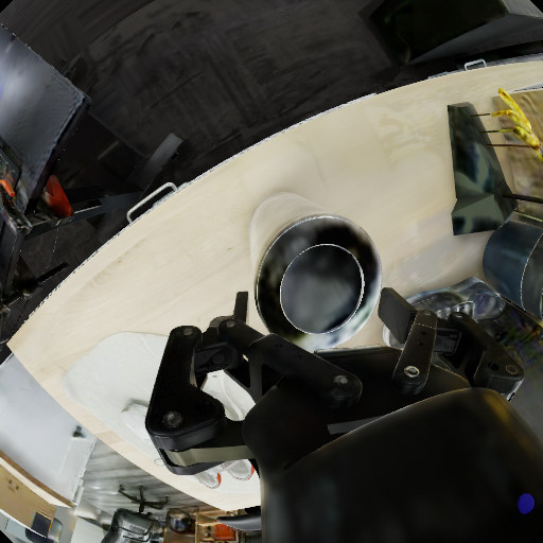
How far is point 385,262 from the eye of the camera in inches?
12.97

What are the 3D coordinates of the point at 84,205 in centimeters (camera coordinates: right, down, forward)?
(-39.1, -13.8, 42.9)

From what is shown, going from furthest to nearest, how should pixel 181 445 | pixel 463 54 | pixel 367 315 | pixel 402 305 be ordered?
1. pixel 463 54
2. pixel 367 315
3. pixel 402 305
4. pixel 181 445

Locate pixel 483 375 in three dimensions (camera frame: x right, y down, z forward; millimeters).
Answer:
(82, 40, 70)

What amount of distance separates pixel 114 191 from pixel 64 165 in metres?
0.398

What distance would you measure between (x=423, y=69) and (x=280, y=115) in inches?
35.22

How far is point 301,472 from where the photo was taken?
0.038 m

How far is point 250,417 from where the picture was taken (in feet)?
0.219

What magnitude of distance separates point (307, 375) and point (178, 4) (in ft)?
5.074

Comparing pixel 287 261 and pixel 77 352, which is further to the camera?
pixel 77 352

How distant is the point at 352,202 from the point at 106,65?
1372 millimetres

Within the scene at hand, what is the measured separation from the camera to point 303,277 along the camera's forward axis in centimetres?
14.9

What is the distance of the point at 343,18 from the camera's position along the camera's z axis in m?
0.814

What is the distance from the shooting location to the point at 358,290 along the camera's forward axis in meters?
0.158

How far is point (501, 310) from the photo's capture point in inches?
11.81

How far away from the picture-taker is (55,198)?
337 millimetres

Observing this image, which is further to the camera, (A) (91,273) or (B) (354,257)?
(A) (91,273)
